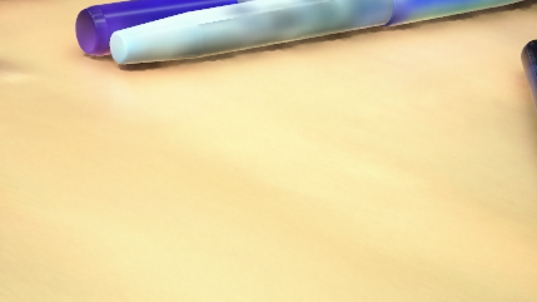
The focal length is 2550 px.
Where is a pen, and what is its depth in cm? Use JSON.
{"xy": [262, 18], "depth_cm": 59.6}
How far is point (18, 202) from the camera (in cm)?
49.9
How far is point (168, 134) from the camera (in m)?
0.540
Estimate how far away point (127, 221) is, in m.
0.491
